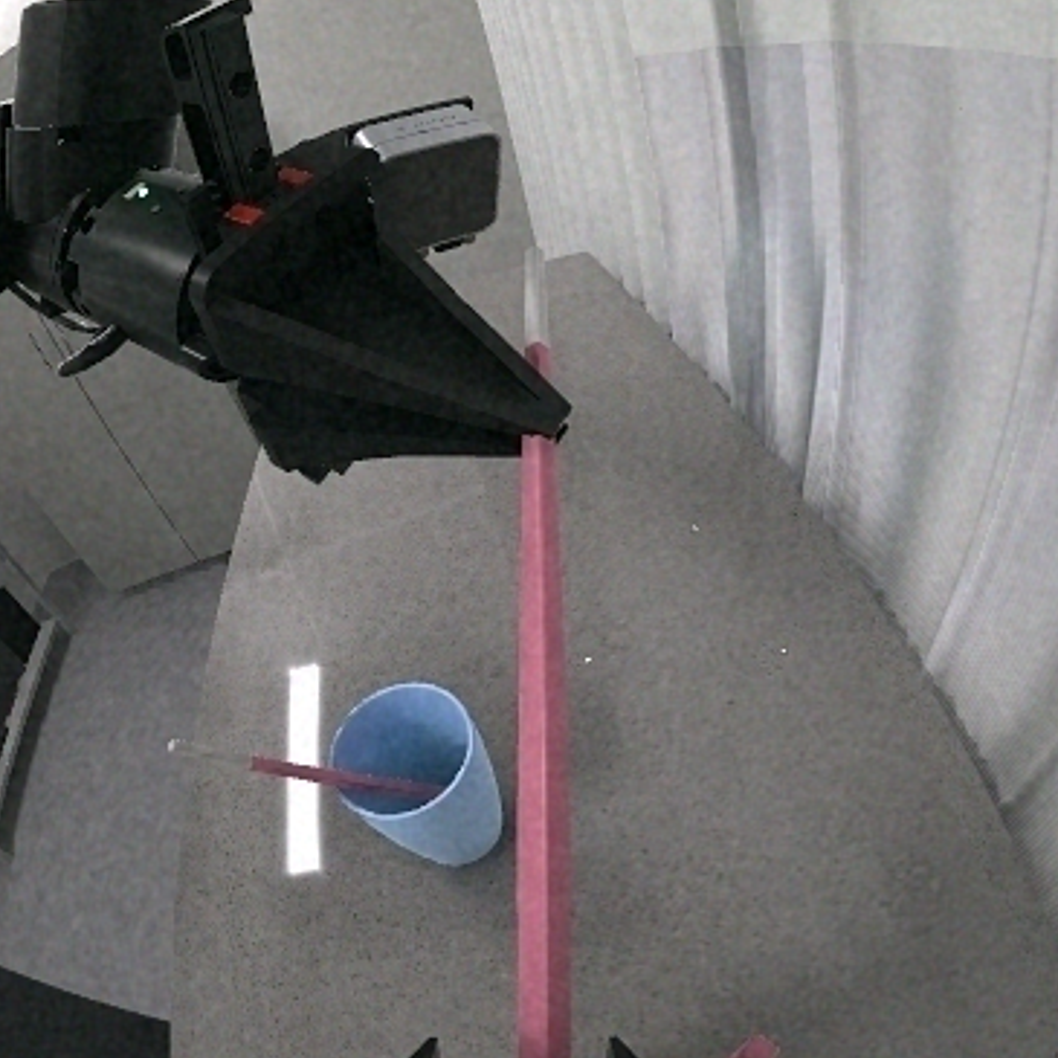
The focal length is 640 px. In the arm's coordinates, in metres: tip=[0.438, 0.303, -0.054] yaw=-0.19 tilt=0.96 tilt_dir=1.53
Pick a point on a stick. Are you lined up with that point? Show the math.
Stick: at (537, 555)
Where the gripper would land, going straight down: (526, 1049)
Gap right in the picture: about 0.011 m
Gap up in the picture: about 0.091 m
Picture right, in the arm's axes = (cos(yaw), sin(yaw)) = (cos(-0.19), sin(-0.19)) = (0.982, -0.189)
Picture up, in the arm's axes = (-sin(yaw), cos(yaw)) = (0.189, 0.982)
Move = gap right * picture right + gap up * picture up = 0.011 * (0.982, -0.189) + 0.091 * (0.189, 0.982) = (0.028, 0.087) m
New position = tip + move = (0.438, 0.303) + (0.028, 0.087) = (0.466, 0.390) m
Distance to move = sqrt(0.028^2 + 0.087^2) = 0.091 m
Lined up (within 0.02 m)? 0.091 >= 0.02, so no
